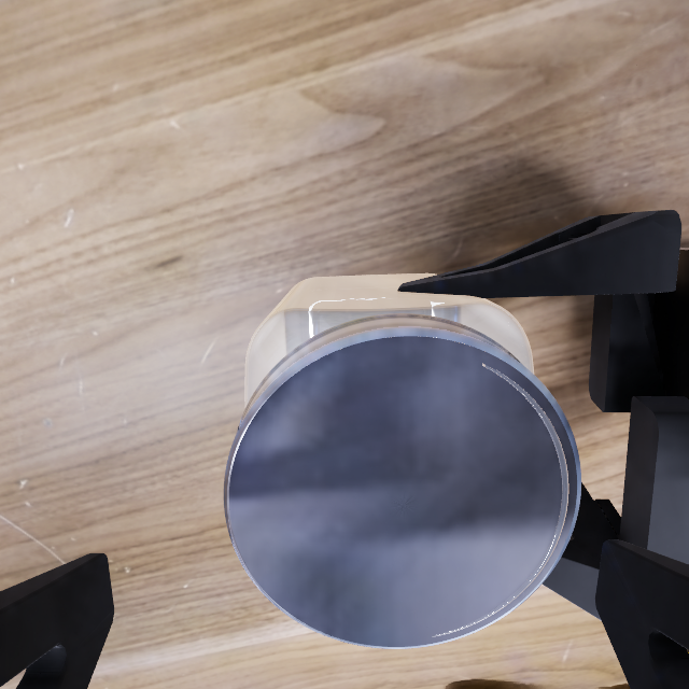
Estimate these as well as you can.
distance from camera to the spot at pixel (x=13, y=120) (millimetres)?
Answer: About 213 millimetres
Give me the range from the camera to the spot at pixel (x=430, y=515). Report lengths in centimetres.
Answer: About 11.2 centimetres
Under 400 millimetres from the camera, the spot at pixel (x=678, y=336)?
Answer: Yes
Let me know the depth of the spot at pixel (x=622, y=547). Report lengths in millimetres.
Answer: About 79 millimetres
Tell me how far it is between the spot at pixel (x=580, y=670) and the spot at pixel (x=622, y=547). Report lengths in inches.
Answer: About 10.9 inches
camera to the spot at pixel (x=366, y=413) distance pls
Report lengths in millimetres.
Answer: About 106 millimetres
